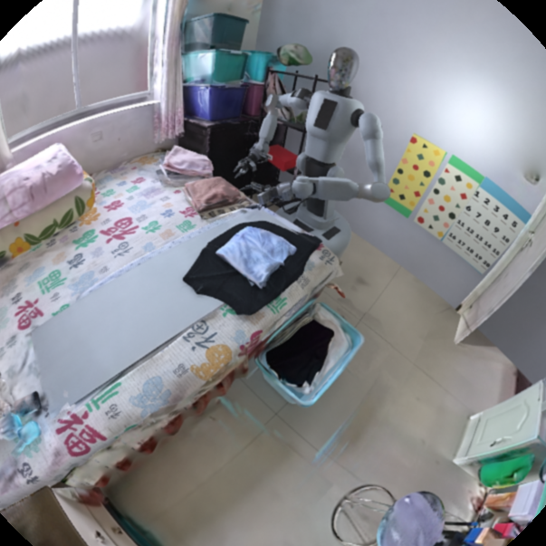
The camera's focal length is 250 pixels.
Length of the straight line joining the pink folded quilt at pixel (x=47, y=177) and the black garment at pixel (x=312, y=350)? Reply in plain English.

Close to 1660 millimeters.

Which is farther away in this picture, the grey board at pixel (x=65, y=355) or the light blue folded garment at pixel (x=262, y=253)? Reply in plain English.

I think the light blue folded garment.

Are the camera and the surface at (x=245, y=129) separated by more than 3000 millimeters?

No.

